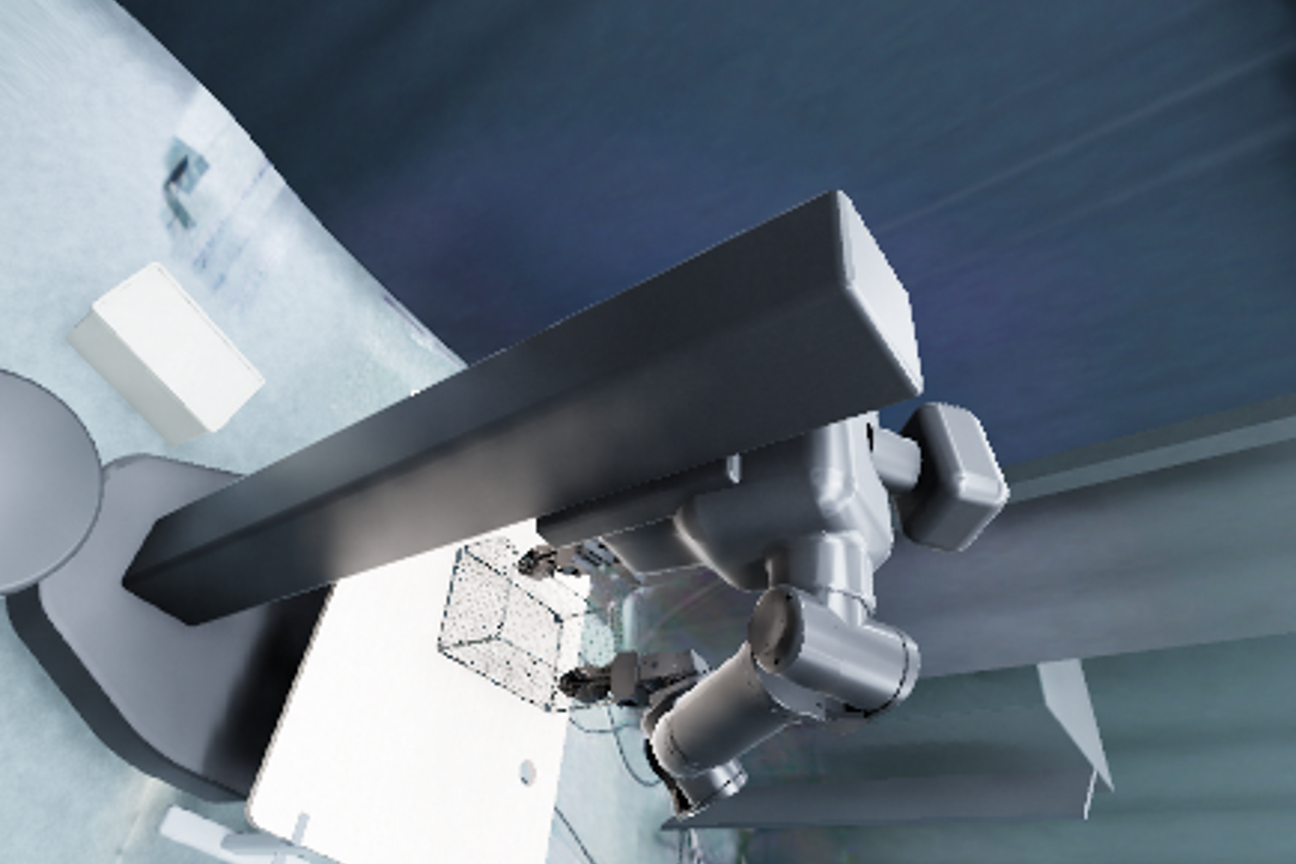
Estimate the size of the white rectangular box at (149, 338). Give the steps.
Real span ≈ 35.0 cm
Opposite edges: (106, 295), (229, 418)
Span in the image = √((229 - 106)² + (418 - 295)²) = 174 px
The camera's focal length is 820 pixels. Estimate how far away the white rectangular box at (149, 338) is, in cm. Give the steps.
Depth = focal length × real span / span in the image = 820 × 35.0 / 174 = 164.9 cm
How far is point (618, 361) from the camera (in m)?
0.820
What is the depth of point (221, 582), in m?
1.330
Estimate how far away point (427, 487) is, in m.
1.012
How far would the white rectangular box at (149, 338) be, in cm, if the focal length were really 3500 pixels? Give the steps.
Depth = focal length × real span / span in the image = 3500 × 35.0 / 174 = 704.0 cm
